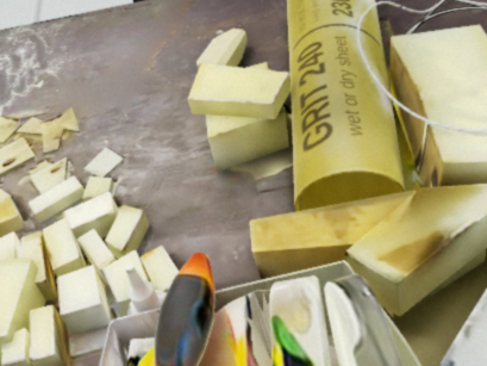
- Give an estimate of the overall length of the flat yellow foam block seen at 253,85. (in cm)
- approximately 7.0 cm
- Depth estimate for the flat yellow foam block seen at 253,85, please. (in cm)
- approximately 54.0 cm
